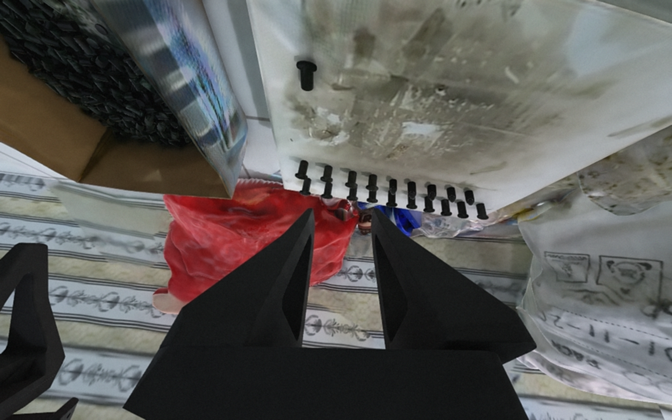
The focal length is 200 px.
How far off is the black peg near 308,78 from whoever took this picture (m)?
approx. 0.137 meters

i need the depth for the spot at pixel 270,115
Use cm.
approx. 17.8 centimeters

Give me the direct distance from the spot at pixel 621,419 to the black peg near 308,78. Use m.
approx. 0.905 meters

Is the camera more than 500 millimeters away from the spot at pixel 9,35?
no

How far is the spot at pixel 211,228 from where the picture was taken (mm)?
approx. 444 millimeters

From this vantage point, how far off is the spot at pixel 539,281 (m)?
approx. 0.380 meters

